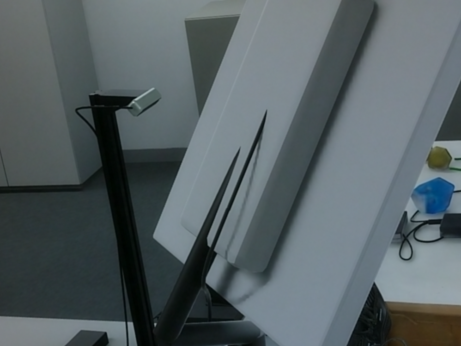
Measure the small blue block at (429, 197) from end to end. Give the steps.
Real size ≈ 11.1 cm
Edges: (414, 204), (454, 188)
Size in pixels = √((454 − 414)² + (204 − 188)²) = 43 px
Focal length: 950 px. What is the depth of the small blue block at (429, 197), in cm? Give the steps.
Distance from the camera = focal length × real size ÷ size in pixels = 950 × 11.1 ÷ 43 = 245.2 cm
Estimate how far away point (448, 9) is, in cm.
67.4
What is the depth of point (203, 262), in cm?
80.6
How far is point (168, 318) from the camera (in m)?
0.814
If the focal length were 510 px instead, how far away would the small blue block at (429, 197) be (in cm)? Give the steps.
Distance from the camera = focal length × real size ÷ size in pixels = 510 × 11.1 ÷ 43 = 131.7 cm
